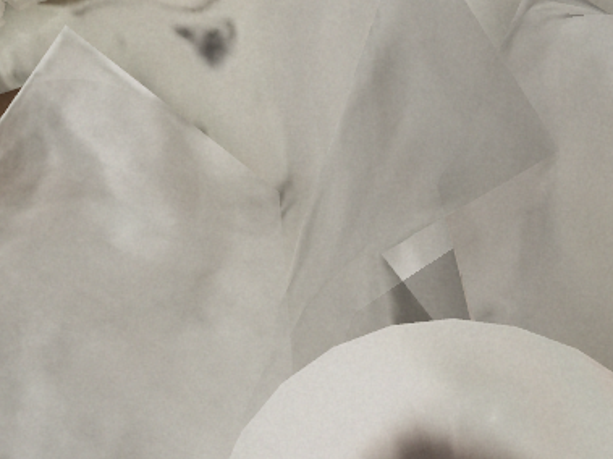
measured depth of the point at (139, 71) = 16 inches
dist the point at (277, 84) to the white crumpled plastic bag at (466, 136) = 4 inches
the white crumpled plastic bag at (466, 136) distance to camera = 13 inches
spatial distance the point at (605, 404) to the point at (287, 254) = 9 inches
the point at (432, 261) observed depth = 14 inches
